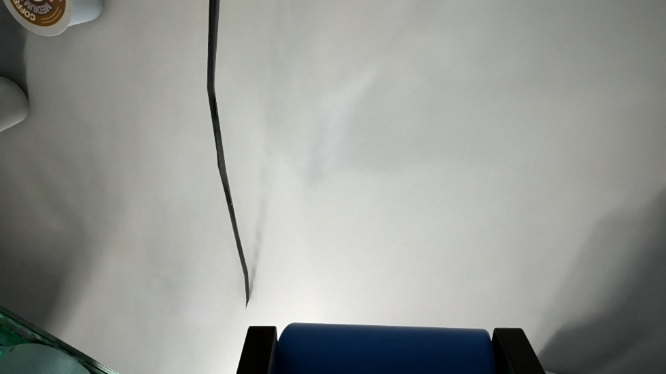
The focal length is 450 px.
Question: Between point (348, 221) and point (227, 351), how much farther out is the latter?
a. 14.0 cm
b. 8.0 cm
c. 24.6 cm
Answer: b.

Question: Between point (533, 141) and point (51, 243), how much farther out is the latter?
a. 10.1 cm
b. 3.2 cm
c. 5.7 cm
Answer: a.

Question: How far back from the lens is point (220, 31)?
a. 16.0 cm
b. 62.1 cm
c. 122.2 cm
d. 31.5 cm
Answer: d.

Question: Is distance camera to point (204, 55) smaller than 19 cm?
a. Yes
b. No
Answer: b.

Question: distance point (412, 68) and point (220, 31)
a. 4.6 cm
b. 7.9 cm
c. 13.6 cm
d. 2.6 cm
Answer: c.

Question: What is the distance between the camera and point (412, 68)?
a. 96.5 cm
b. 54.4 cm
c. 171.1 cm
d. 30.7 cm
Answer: d.

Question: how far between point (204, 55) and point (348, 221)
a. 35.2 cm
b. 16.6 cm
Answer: b.

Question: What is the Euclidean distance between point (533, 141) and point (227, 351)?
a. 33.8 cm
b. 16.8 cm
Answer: a.

